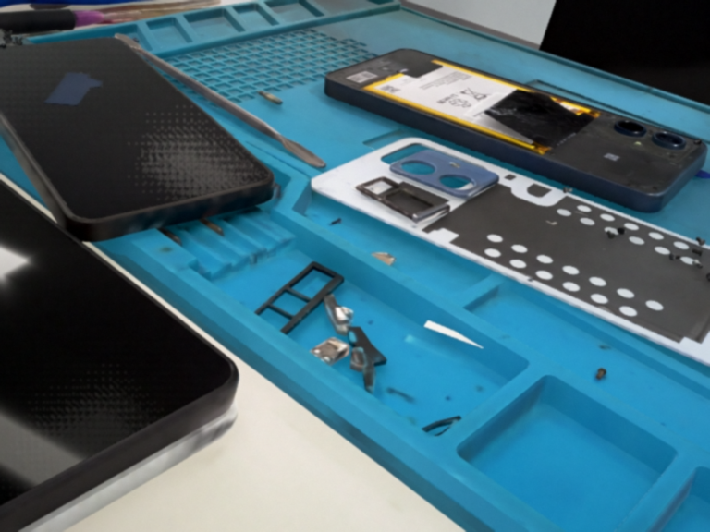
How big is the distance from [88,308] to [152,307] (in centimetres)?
1.6

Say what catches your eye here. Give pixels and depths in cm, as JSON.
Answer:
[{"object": "black sim tray", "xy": [337, 279], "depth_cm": 23.6}, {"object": "steel double ended spudger", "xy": [201, 90], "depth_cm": 34.7}, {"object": "purple black screwdriver", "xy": [41, 18], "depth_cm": 40.8}, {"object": "black open phone", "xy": [412, 78], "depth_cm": 37.2}]

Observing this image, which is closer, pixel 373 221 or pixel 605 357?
pixel 605 357

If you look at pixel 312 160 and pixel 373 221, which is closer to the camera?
pixel 373 221

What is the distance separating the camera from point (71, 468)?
155 mm

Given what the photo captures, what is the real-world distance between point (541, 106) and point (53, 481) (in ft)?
0.871

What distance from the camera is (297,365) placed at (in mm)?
193

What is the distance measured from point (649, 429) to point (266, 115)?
0.220m

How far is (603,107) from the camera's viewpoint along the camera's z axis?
396 mm

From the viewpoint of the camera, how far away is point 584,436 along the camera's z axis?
0.194 metres

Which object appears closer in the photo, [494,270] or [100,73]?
[494,270]

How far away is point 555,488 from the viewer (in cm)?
17.8

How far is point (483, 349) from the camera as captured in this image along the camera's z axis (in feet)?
0.694

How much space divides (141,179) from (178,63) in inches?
6.26

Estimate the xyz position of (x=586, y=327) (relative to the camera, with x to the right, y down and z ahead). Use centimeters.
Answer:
(6.9, 1.8, 23.0)

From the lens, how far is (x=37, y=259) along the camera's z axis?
21.4 cm

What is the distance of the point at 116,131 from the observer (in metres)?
0.277

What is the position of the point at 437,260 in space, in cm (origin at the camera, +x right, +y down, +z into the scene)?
(2.8, -0.2, 25.6)
